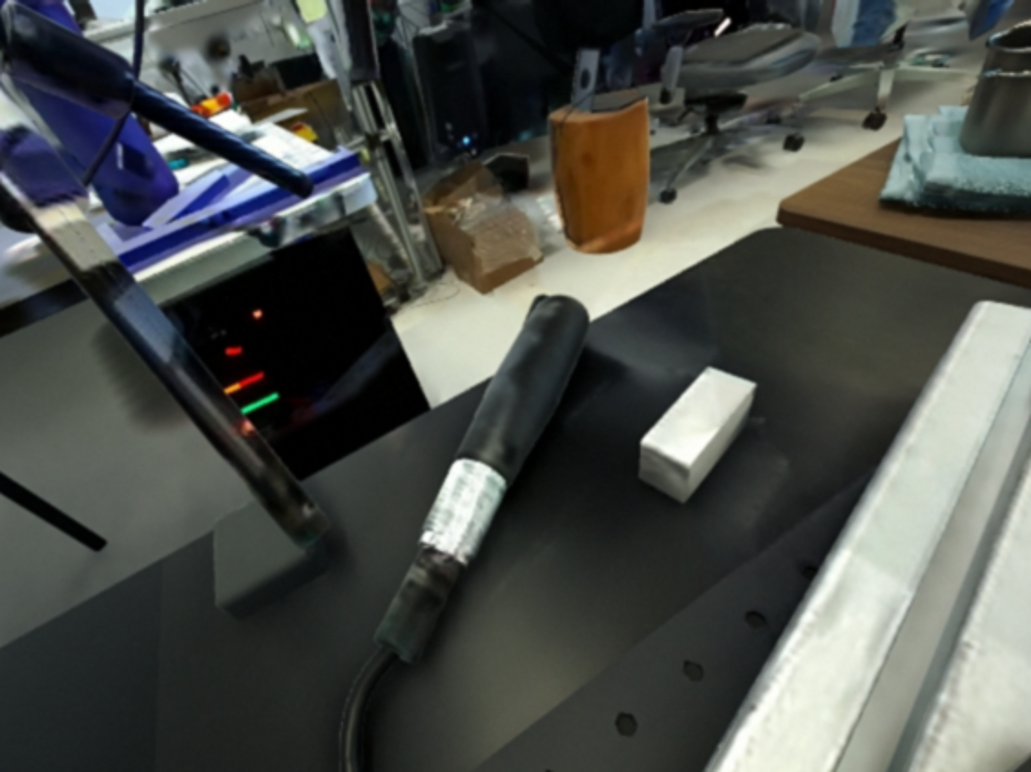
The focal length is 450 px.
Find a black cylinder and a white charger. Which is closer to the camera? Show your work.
Black cylinder: pixel (548, 345), depth: about 22.5 cm
White charger: pixel (708, 407), depth: about 18.2 cm
Compare the depths: 18.2 < 22.5
Answer: white charger
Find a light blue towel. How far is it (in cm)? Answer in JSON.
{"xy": [1017, 183], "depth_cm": 29.3}
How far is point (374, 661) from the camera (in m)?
0.152
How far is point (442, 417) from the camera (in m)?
0.257
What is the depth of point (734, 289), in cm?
27.3
